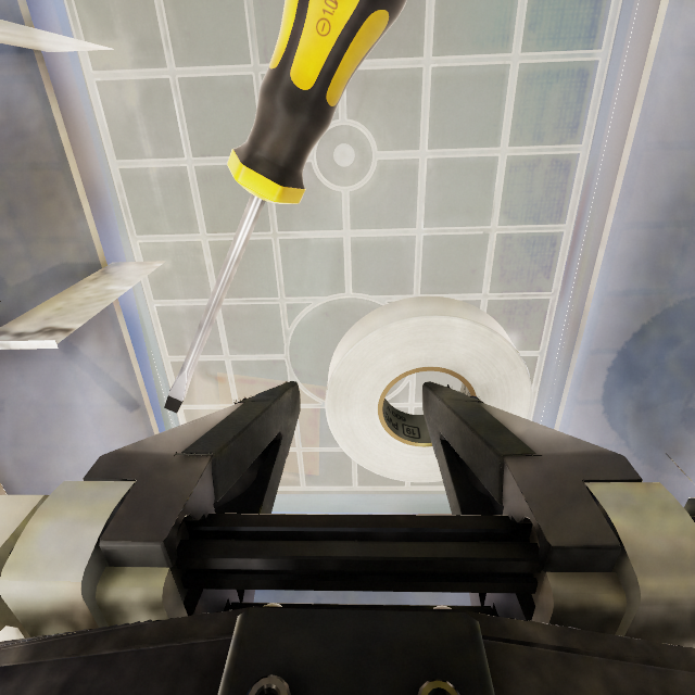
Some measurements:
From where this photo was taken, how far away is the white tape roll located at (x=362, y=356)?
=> That's 5.7in.
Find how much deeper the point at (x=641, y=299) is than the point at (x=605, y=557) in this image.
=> Estimated 2.0in.
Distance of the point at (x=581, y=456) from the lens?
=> About 3.3in.
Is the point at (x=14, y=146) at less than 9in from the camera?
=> yes
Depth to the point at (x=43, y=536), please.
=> Maybe 2.8in.
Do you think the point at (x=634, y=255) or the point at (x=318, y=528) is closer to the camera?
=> The closer one is the point at (x=318, y=528).
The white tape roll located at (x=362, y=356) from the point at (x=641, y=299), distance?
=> It's about 3.2in.
